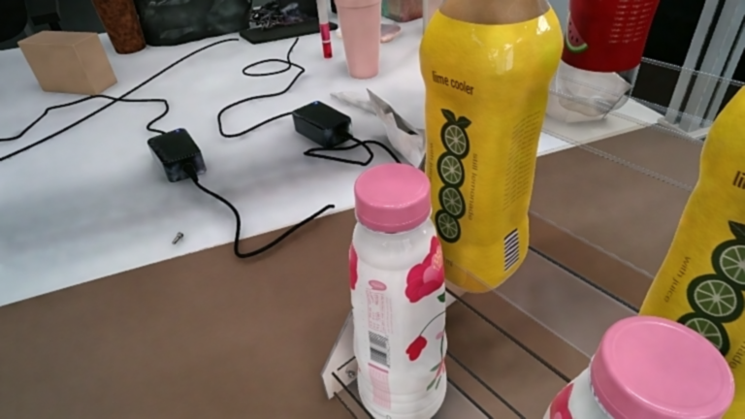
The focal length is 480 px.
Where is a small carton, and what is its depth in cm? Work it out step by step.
Location: (84, 67)
Edges: (36, 77), (103, 48)
Span in pixels = √((103 − 36)² + (77 − 48)²) = 73 px
Physical span ≈ 14.0 cm
Distance = focal length × physical span ÷ span in pixels = 480 × 14.0 ÷ 73 = 92.1 cm
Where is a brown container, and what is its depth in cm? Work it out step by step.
Location: (116, 20)
Edges: (104, 29), (137, 18)
Span in pixels = √((137 − 104)² + (29 − 18)²) = 35 px
Physical span ≈ 6.9 cm
Distance = focal length × physical span ÷ span in pixels = 480 × 6.9 ÷ 35 = 94.6 cm
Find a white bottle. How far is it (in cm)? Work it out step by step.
Location: (403, 331)
Edges: (353, 315), (445, 310)
Span in pixels = √((445 − 353)² + (315 − 310)²) = 92 px
Physical span ≈ 5.5 cm
Distance = focal length × physical span ÷ span in pixels = 480 × 5.5 ÷ 92 = 28.7 cm
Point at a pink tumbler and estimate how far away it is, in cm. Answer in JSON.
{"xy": [366, 15], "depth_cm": 77.4}
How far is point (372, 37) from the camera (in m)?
0.805
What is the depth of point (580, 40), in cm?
28.1
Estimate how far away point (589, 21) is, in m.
0.272
